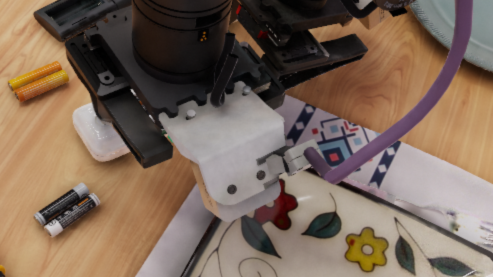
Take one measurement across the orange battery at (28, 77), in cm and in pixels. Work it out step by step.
True span ≈ 4.4 cm
Opposite edges: (9, 87), (59, 63)
Span in the image = √((59 − 9)² + (87 − 63)²) = 55 px
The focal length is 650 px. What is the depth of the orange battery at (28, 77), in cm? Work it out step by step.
Distance = focal length × true span / span in the image = 650 × 4.4 / 55 = 52.0 cm
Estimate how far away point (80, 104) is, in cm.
53.0
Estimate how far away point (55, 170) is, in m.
0.494
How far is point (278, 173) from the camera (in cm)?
38.3
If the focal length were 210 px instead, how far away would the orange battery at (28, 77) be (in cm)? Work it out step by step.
Distance = focal length × true span / span in the image = 210 × 4.4 / 55 = 16.8 cm
